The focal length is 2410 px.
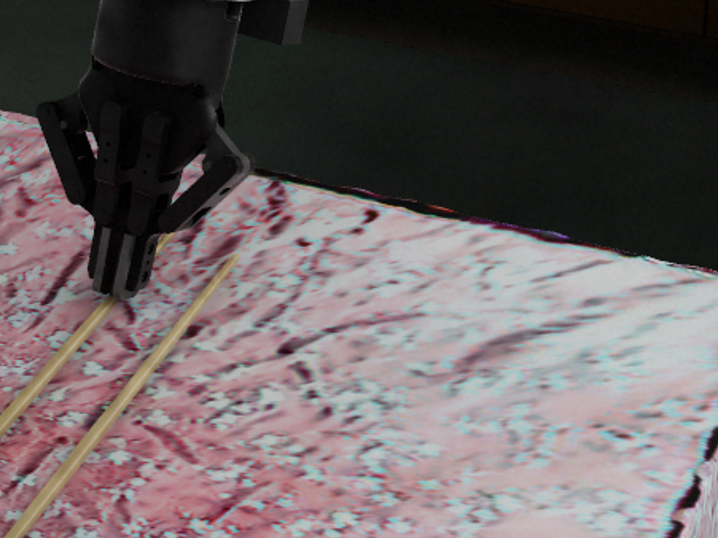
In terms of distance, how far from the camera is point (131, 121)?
1.302 m

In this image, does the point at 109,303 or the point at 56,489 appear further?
the point at 109,303

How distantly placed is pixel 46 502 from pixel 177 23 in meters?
0.259

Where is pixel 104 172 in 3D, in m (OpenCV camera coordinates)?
(-0.138, -0.052, 1.305)

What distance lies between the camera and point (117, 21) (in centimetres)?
127.0

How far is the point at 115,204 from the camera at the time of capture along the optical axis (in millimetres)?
1313

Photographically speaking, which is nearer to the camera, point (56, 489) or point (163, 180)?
point (56, 489)

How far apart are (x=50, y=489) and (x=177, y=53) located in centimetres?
23.8

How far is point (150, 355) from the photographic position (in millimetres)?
1289

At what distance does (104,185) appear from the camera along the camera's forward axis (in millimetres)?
1312

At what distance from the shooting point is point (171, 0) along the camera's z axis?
1.258m

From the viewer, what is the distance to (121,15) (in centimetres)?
126.7

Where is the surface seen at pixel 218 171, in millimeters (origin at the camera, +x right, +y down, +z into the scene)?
(-75, -52, 1284)

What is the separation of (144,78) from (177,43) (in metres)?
0.040

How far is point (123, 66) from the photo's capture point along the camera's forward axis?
1.270 metres

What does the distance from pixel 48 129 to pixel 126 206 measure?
60 millimetres
